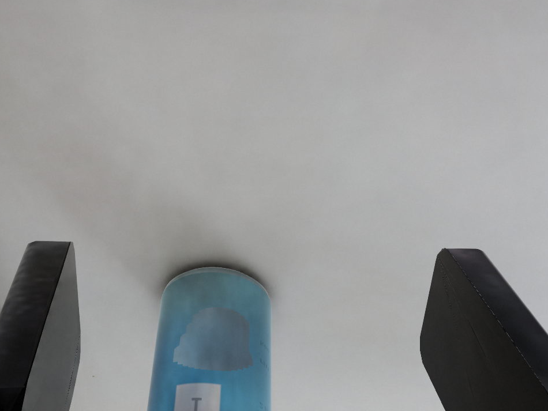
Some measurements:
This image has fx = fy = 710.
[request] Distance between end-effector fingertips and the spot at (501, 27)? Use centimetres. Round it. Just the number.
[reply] 20
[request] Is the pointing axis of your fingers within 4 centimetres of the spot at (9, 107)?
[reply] No.
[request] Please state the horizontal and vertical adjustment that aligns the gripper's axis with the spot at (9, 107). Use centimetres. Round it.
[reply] left: 9, down: 5
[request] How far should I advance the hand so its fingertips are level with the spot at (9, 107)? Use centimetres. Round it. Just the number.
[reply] 20
